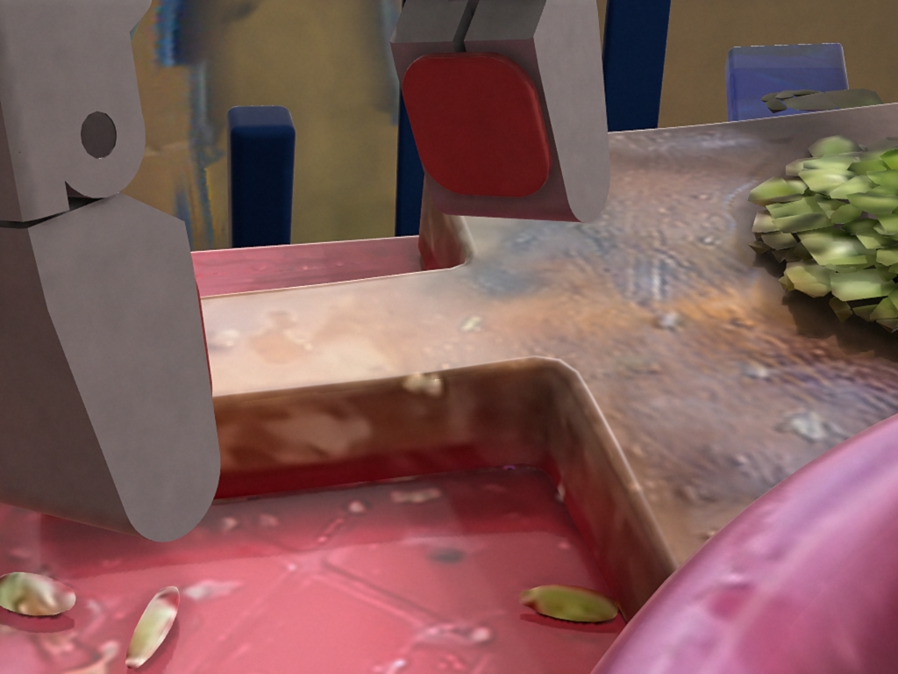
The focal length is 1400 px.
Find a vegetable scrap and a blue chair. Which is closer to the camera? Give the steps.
Vegetable scrap: at (27, 588), depth ≈ 30.2 cm
Blue chair: at (249, 130), depth ≈ 91.9 cm
Comparison: 30.2 < 91.9
Closer to the camera: vegetable scrap
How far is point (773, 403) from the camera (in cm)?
34.2
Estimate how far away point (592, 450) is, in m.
0.329
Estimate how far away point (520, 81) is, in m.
0.268
